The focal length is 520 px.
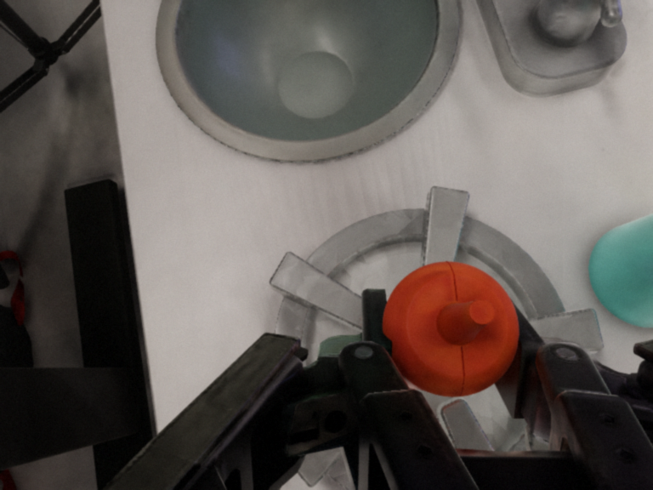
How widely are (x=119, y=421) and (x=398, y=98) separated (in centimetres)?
49.9

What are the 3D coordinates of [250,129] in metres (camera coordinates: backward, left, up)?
(-0.312, 0.046, 0.069)

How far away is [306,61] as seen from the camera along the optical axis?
1.141 feet

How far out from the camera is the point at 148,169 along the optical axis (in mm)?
269

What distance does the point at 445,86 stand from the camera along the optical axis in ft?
0.882

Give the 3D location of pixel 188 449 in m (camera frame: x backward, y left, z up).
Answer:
(-0.085, 0.023, -0.033)

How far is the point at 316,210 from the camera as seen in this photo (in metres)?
0.257

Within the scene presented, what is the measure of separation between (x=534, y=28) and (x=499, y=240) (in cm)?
10.8

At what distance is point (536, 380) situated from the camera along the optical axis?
4.83 inches

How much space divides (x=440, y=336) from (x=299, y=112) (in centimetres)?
24.3

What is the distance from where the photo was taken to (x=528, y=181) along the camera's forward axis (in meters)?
0.253

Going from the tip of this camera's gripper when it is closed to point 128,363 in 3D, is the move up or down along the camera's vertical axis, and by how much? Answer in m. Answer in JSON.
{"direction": "down", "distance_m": 0.128}

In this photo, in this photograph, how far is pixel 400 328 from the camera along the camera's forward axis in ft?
0.424

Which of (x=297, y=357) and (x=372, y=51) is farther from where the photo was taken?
(x=372, y=51)

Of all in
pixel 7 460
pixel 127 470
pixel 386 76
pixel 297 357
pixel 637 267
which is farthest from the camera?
pixel 7 460

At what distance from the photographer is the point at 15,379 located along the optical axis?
1.453 ft

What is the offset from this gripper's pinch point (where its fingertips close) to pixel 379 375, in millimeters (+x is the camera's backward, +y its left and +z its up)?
(56, 22, -5)

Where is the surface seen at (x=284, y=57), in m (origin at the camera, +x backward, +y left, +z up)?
(-0.348, 0.028, 0.126)

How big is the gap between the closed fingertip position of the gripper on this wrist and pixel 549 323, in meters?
0.072

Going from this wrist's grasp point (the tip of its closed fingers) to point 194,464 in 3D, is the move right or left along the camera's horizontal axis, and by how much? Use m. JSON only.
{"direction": "left", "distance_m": 0.055}

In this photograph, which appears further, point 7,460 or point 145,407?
point 145,407

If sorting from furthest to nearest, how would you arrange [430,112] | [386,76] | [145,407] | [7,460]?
[145,407] > [7,460] > [386,76] > [430,112]

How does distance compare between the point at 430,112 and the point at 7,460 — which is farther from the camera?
the point at 7,460

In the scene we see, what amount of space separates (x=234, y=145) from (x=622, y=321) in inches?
7.97

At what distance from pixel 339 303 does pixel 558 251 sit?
10.8 centimetres

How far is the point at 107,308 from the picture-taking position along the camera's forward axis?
67.9cm

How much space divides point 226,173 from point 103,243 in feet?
1.653
